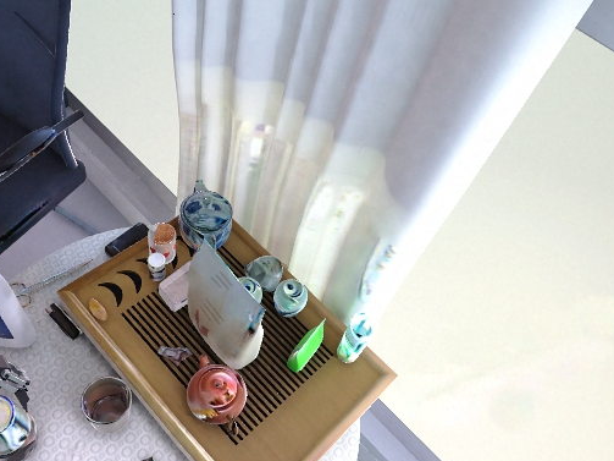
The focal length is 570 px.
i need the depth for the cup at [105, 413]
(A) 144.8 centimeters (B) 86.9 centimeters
B
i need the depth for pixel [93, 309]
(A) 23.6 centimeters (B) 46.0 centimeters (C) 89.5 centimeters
C
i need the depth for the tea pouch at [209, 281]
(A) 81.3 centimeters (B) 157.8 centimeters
A
